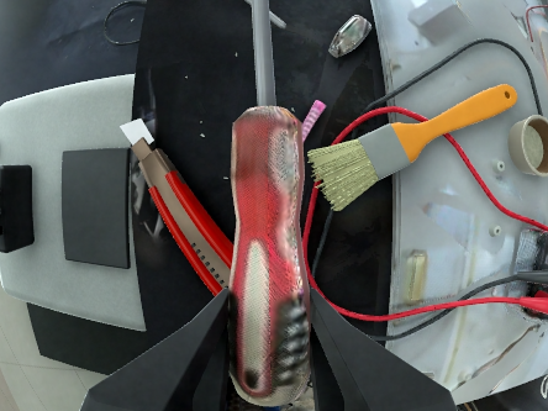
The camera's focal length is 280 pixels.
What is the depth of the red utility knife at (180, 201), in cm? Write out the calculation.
Real span ≈ 2.7 cm
Edge pixels: (161, 216), (192, 193)
Span in pixels = √((192 - 161)² + (216 - 193)²) = 39 px
Depth = focal length × real span / span in pixels = 280 × 2.7 / 39 = 19.4 cm
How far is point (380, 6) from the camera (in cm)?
15.2
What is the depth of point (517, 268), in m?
0.16
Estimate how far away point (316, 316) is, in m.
0.09
